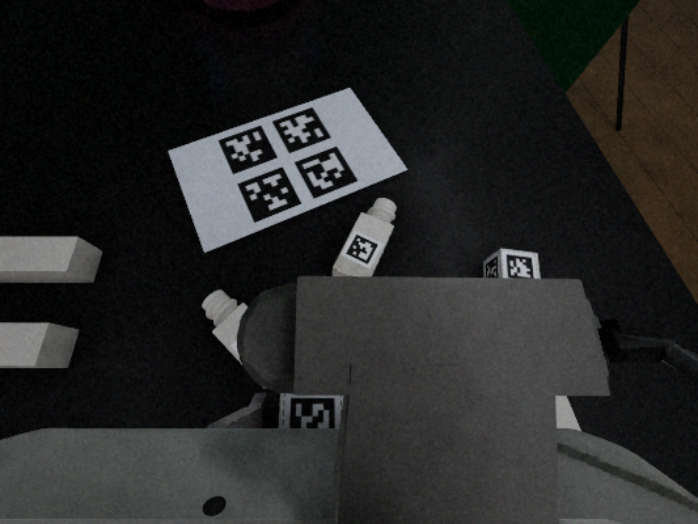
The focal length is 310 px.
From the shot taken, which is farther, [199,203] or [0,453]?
[199,203]

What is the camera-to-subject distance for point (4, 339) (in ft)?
0.66

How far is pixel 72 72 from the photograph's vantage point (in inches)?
13.33

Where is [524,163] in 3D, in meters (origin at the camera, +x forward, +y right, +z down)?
(0.329, 0.176, -0.101)

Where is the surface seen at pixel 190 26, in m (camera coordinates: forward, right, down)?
(0.380, -0.206, -0.303)

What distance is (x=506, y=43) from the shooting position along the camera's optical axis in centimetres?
39.9

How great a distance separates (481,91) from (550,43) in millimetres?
1193

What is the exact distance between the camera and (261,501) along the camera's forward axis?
0.07m

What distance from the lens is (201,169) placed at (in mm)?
297

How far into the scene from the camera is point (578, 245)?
0.30 metres

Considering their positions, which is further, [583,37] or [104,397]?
[583,37]

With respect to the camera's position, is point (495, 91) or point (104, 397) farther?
point (495, 91)

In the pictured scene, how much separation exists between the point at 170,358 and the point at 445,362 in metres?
0.24

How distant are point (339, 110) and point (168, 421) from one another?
0.33m

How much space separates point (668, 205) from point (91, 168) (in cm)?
173.7

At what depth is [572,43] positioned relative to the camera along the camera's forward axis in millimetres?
1215

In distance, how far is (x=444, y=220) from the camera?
0.975ft
